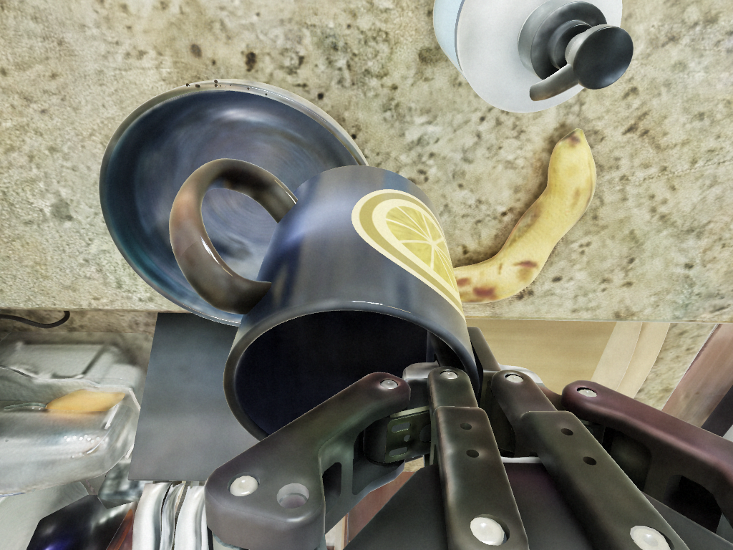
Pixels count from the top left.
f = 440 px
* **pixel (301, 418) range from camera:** 10.3 cm
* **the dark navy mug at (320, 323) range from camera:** 22.1 cm
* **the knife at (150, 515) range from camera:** 41.4 cm
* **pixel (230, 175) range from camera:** 17.0 cm
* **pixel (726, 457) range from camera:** 9.4 cm
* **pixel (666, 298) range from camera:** 41.3 cm
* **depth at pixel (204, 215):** 35.6 cm
